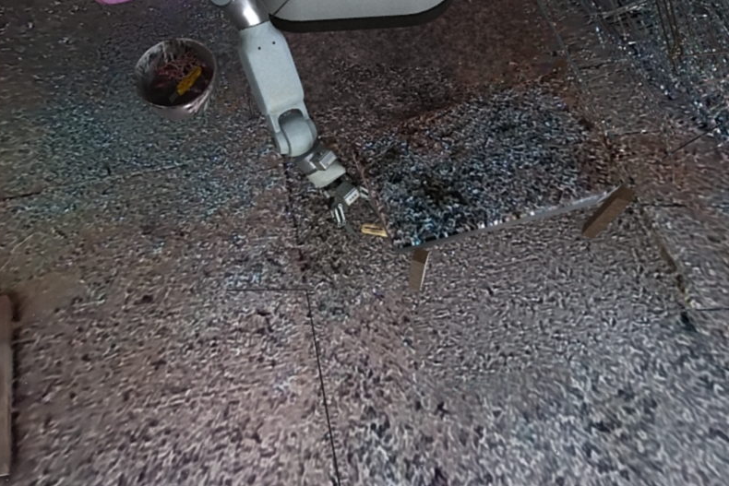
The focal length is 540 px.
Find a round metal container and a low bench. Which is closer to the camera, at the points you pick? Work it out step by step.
Round metal container: pixel (159, 57), depth ≈ 153.0 cm
Low bench: pixel (461, 161), depth ≈ 111.3 cm
Compare the depths: 111.3 < 153.0
Closer to the camera: low bench
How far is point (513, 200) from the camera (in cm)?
107.2
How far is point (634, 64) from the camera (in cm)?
143.9
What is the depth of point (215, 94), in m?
1.495
